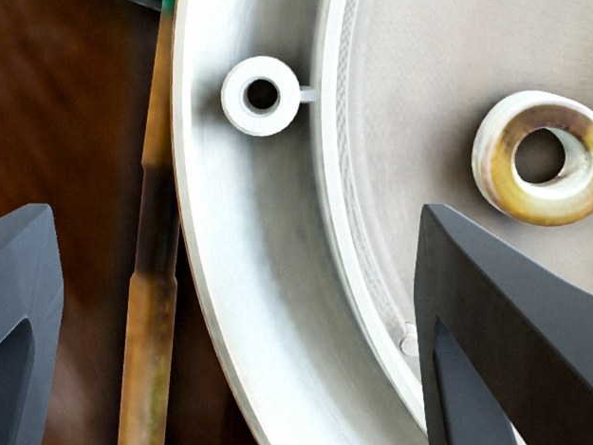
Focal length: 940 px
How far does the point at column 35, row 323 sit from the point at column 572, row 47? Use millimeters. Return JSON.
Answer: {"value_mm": 96}
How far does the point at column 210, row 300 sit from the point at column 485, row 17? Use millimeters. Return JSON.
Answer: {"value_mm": 66}
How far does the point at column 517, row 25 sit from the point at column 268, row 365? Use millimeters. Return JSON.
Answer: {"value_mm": 67}
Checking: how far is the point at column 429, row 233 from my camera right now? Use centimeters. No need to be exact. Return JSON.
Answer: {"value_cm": 11}
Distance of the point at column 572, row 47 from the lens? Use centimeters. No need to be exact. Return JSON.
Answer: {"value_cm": 15}
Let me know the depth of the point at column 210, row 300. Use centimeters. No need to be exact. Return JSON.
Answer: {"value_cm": 12}
